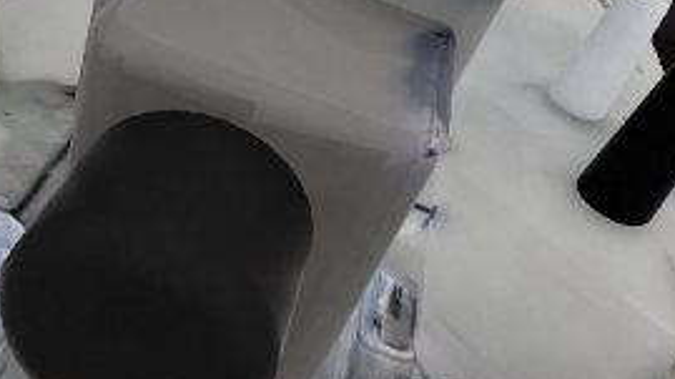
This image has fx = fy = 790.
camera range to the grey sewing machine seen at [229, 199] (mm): 186
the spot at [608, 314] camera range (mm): 497
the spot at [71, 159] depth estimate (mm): 228
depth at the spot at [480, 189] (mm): 554
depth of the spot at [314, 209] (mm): 221
